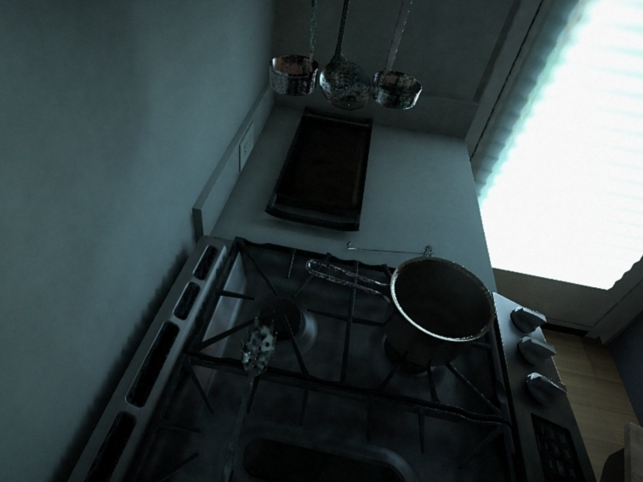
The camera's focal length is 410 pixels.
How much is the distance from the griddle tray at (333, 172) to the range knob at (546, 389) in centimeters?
66.0

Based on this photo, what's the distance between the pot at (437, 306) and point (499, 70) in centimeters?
82.9

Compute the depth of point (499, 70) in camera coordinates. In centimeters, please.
122.4

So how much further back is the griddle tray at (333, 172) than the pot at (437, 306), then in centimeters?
30.9

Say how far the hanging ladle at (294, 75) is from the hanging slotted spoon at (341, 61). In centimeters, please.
7.8

